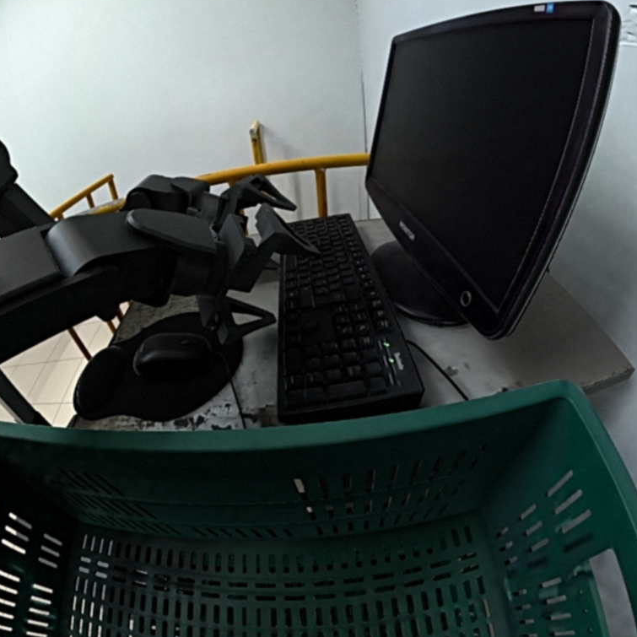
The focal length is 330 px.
Q1. How far from the camera would you say the green plastic crate near [194, 488] is, in millimetres?
A1. 216 mm

Q2. Determine whether the black computer mouse near [159, 359] or the yellow metal railing near [350, 159] is closer to the camera.
A2. the black computer mouse

Q3. Please report the distance between the lens and point [234, 532]. Give it in millimetres.
A3. 302 mm

Q4. Compute the norm of the vector from the black monitor near [475, 191] to the black keyboard near [341, 339]. Give it in millimetres.
A4. 209 mm

Q5. Depth estimate for the black keyboard near [341, 339], please. Give it in millimetres.
A5. 350 mm

Q6. Length of the straight line joining the green plastic crate near [194, 488] and the black computer mouse near [159, 359], in millimetres?
A6. 175 mm

Q7. Find the depth of the black monitor near [475, 191]. Give it in millimetres.
A7. 279 mm

Q8. How far into the scene is point [546, 175], counting from the camera, in millimetres?
A8. 188 mm

